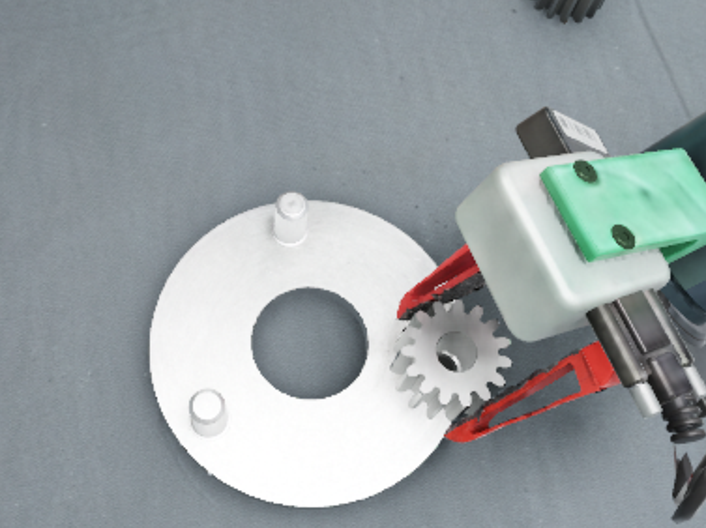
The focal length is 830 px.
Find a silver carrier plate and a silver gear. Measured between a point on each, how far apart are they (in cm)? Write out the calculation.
Silver carrier plate: at (225, 440), depth ≈ 33.8 cm
Silver gear: at (444, 390), depth ≈ 30.1 cm
Difference in the image plane ≈ 8.8 cm
Depth difference = 33.8 - 30.1 = 3.7 cm
Distance = sqrt(difference in the image plane^2 + depth difference^2) = sqrt(8.8^2 + 3.7^2) = 9.5 cm
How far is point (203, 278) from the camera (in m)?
0.366
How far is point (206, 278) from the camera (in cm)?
36.6
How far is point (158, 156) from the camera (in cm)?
39.8
